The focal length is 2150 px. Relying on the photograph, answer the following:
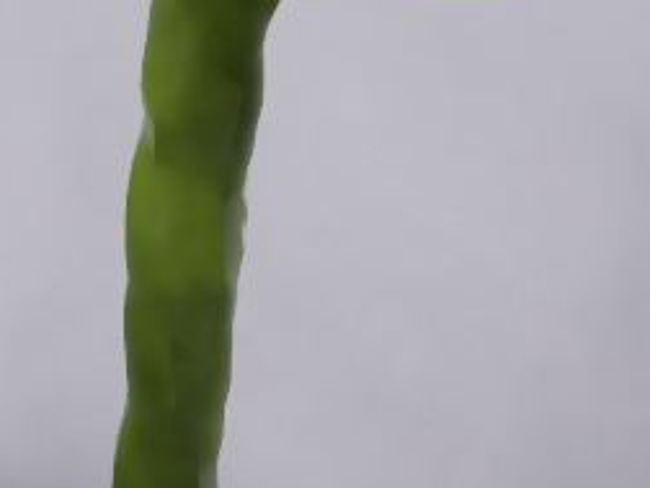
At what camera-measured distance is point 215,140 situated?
10.3 cm

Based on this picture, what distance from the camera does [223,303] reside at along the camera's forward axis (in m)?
0.108

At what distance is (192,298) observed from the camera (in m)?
0.107

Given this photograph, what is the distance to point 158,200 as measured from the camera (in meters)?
0.105

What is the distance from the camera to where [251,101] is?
10.3 cm
